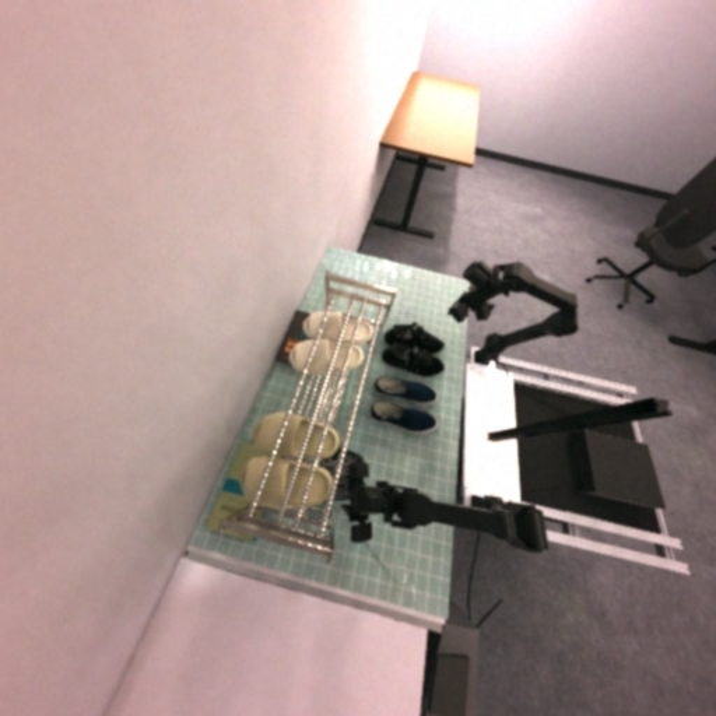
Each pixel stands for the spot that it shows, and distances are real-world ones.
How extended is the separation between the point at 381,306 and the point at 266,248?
0.382 meters

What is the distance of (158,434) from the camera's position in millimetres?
500

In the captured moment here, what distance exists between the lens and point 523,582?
137.8 cm

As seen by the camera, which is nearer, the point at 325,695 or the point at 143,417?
the point at 143,417

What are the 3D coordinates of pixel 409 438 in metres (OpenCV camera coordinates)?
(0.198, 0.312, 0.927)

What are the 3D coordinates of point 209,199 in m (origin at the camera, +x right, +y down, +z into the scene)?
(-0.285, -0.303, 0.456)

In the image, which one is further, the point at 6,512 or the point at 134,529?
the point at 134,529

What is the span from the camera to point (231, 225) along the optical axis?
21.07 inches

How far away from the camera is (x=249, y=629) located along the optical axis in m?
0.675

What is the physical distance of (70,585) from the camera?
1.325ft

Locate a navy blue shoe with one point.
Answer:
(430, 397)

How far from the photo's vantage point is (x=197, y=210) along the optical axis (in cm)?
43.9

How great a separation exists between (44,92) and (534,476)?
142.8cm

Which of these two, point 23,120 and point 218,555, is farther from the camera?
point 218,555

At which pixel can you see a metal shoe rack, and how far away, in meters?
(287, 537), 0.441 meters

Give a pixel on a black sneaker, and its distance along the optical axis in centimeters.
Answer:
(397, 360), 99.0 centimeters

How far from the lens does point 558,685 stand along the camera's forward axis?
1.215 meters

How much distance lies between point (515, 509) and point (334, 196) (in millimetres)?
1375

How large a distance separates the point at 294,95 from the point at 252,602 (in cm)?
141.1

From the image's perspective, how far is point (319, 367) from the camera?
733 millimetres
